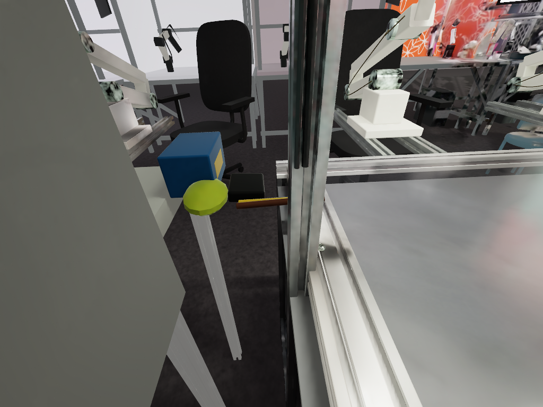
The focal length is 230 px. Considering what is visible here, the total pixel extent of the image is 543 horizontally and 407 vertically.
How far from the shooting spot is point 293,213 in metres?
0.21

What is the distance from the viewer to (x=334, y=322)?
0.719 ft

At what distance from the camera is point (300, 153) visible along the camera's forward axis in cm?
17.7

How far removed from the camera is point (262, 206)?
33.6cm

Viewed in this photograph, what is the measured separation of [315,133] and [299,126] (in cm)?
2.6

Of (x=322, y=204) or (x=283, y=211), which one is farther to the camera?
(x=283, y=211)

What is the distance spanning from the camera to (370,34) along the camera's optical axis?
1301 millimetres

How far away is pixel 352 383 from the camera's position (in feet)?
0.59

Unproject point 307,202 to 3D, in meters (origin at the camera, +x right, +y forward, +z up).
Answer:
(0.034, 0.215, 0.001)

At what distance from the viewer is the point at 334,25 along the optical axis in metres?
0.13

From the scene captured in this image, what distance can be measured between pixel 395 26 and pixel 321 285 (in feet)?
1.95

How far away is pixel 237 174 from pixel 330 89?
282 millimetres

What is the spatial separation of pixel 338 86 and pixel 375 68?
0.24 metres

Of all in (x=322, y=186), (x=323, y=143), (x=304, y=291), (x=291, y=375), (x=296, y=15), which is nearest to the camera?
(x=296, y=15)

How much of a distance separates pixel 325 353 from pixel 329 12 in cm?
24.4

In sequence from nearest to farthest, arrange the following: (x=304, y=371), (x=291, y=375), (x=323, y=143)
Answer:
(x=323, y=143), (x=304, y=371), (x=291, y=375)

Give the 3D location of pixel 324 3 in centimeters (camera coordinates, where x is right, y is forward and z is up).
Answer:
(3.1, 13.4, 11.8)

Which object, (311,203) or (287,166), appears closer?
(311,203)

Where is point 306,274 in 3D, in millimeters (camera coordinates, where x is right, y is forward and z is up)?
(40, 262, -81)

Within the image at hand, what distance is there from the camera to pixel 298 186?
194mm

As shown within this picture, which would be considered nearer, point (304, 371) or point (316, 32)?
point (316, 32)

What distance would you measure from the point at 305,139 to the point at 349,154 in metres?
1.15

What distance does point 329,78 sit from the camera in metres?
0.15
